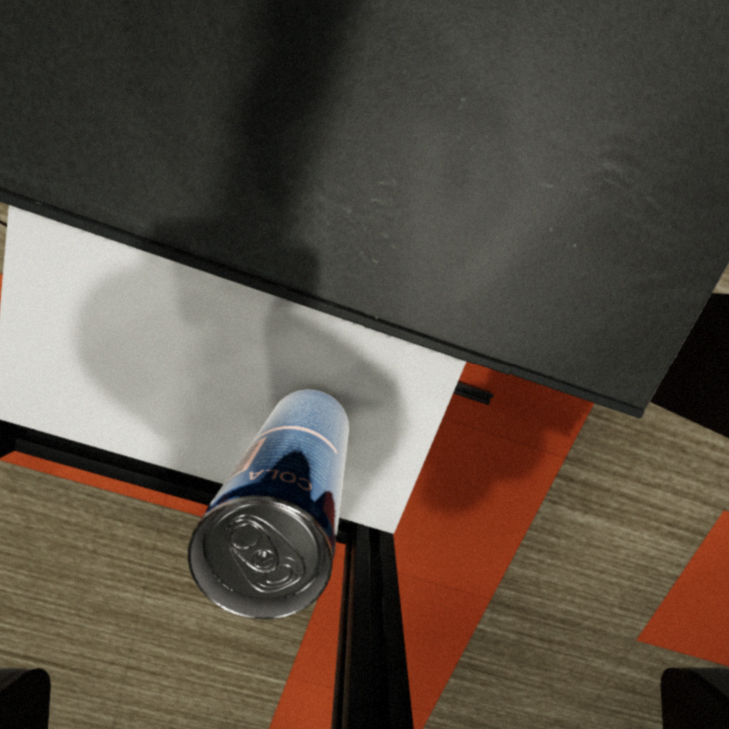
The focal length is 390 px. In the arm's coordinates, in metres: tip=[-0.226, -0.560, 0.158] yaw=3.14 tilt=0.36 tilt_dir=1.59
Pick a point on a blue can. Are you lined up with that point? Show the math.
Blue can: at (249, 565)
Going straight down, the gripper lands at: (364, 371)
Offset right in the image ~ -0.041 m
Offset up in the image ~ -0.039 m
Image right, in the arm's axes = (cos(yaw), sin(yaw)) = (cos(3.14), sin(3.14)) = (-1.000, 0.002)
Image up, in the arm's axes = (-sin(yaw), cos(yaw)) = (-0.002, -1.000)
Move = offset right * image right + offset up * image up = -0.041 * (-1.000, 0.002) + (-0.039) * (-0.002, -1.000) = (0.041, 0.039) m
Target = tip + move = (-0.226, -0.560) + (0.041, 0.039) = (-0.185, -0.521) m
Distance to move = sqrt(0.041**2 + 0.039**2) = 0.057 m
Lined up (within 0.02 m)? 0.057 >= 0.02, so no
